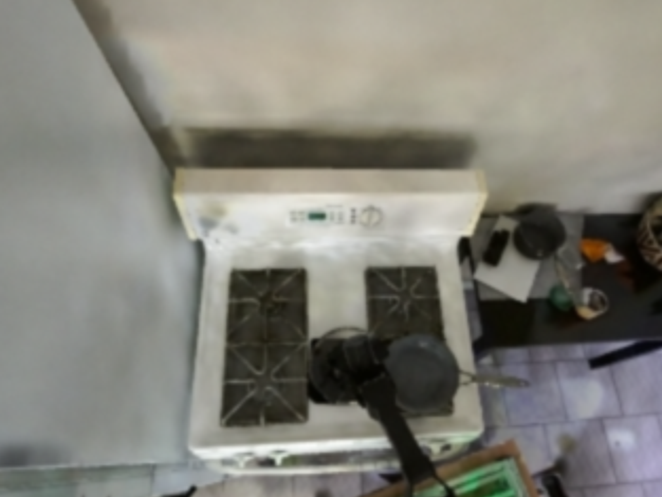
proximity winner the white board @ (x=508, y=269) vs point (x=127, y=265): Point (x=127, y=265).
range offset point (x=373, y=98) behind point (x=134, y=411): 24 cm.
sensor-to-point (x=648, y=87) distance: 101 cm.
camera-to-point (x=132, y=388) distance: 81 cm.
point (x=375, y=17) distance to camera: 88 cm.
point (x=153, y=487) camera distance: 86 cm.
